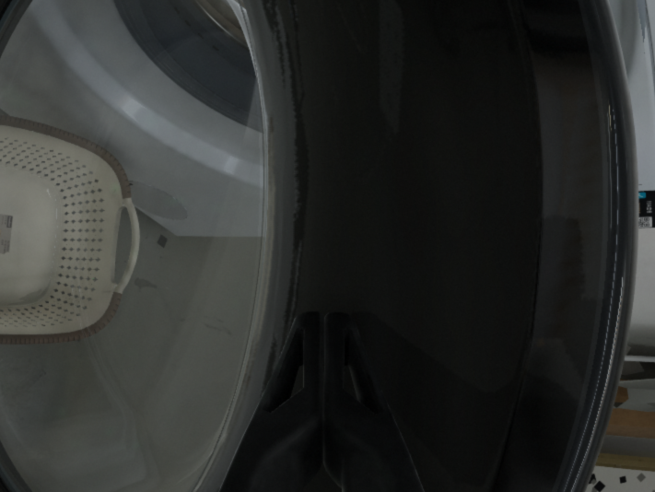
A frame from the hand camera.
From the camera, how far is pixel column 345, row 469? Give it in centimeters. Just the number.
6.9

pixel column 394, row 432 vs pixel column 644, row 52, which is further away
pixel column 644, row 52

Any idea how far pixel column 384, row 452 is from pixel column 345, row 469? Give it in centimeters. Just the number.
0.7

